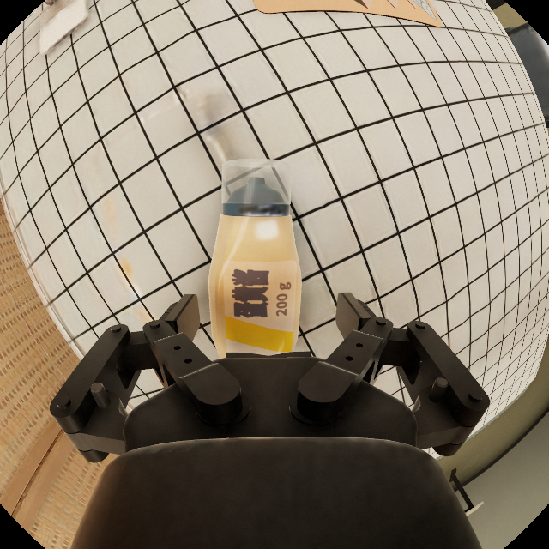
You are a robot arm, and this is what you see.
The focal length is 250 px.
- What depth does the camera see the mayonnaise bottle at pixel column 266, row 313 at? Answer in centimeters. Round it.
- 16 cm.
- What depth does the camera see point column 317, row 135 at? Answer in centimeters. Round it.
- 16 cm.
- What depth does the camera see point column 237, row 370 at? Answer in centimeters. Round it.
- 8 cm.
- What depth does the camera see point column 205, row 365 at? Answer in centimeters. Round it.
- 7 cm.
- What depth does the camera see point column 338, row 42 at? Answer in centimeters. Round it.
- 14 cm.
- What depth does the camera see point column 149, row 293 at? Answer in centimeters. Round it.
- 19 cm.
